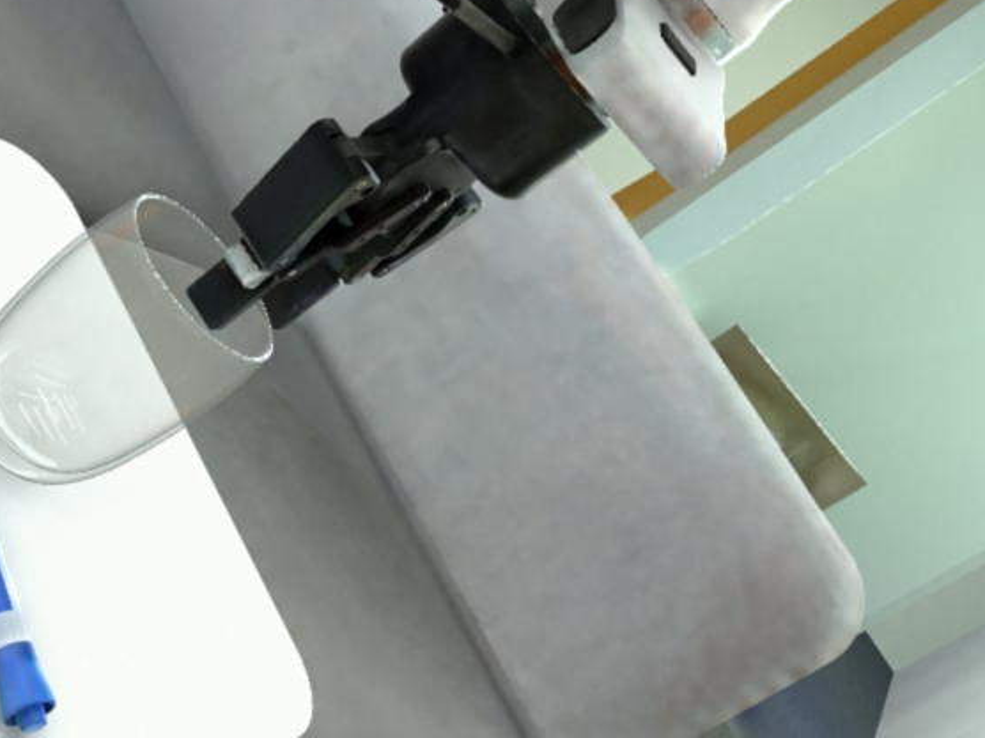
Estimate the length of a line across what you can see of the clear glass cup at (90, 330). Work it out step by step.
Real size ~ 8.3 cm
Edge pixels: (43, 267), (170, 436)
Apparent size = sqrt((170 - 43)**2 + (436 - 267)**2) = 211 px
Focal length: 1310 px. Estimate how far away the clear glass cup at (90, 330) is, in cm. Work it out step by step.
Distance from the camera = focal length * real size / apparent size = 1310 * 8.3 / 211 = 51.5 cm
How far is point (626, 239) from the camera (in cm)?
143.5
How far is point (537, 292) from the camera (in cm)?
145.3
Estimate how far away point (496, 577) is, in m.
1.426
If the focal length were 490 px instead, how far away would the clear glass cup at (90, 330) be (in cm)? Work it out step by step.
Distance from the camera = focal length * real size / apparent size = 490 * 8.3 / 211 = 19.3 cm
